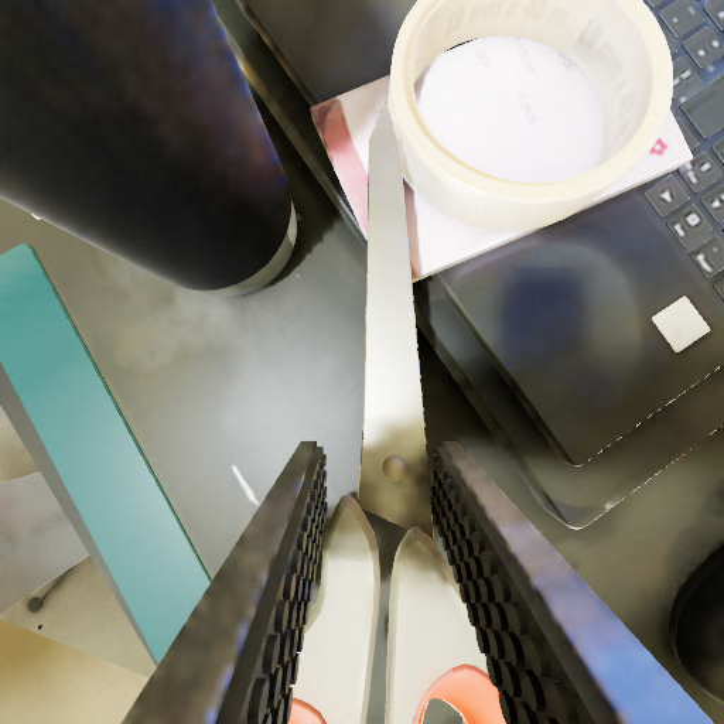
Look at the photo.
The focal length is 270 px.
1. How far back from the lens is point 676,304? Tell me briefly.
Its depth is about 11.6 cm.
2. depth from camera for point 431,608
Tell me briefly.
The camera is 7.0 cm from point 431,608.
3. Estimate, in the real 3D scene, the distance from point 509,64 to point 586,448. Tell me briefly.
Straight line: 16.6 cm.
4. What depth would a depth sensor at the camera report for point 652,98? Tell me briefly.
Somewhere near 9.4 cm.
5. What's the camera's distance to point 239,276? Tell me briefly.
Estimated at 12.2 cm.
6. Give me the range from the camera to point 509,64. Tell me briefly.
Depth: 11.5 cm.
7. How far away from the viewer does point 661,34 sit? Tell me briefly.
9.5 cm, roughly.
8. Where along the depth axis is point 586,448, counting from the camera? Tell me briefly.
Roughly 11.4 cm from the viewpoint.
